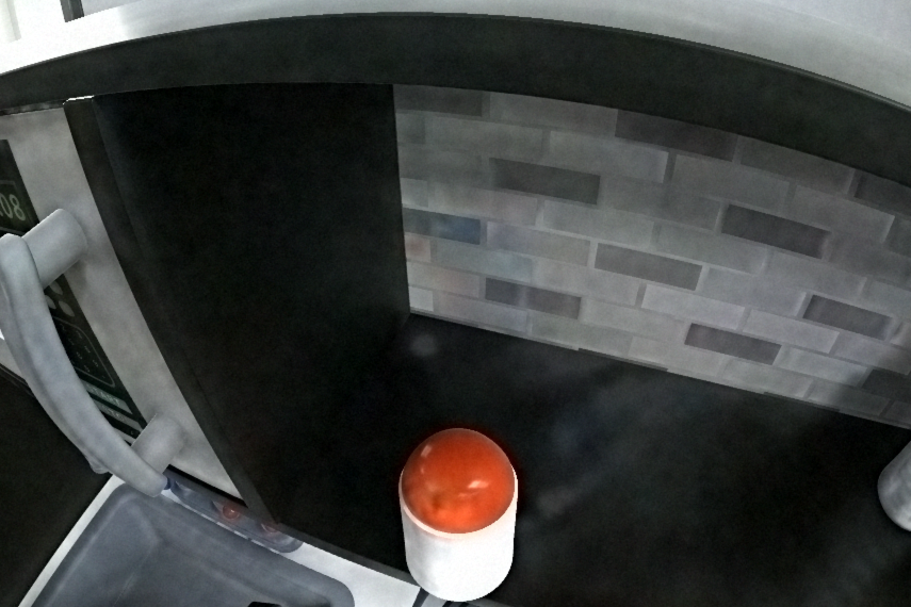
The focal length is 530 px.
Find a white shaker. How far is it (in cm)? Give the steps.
Location: (452, 563)
Edges: (401, 514), (515, 514)
Apparent size = 515 − 401 = 114 px
Actual size ≈ 3.0 cm
Distance from the camera = focal length × actual size / apparent size = 530 × 3.0 / 114 = 13.9 cm
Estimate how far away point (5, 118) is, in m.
0.09
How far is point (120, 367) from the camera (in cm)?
14.9
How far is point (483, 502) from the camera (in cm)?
12.3
